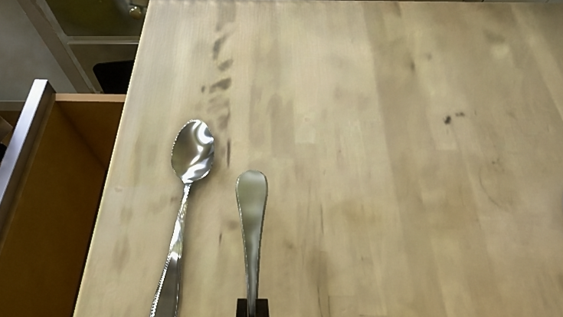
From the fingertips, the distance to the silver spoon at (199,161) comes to 0.19 m.
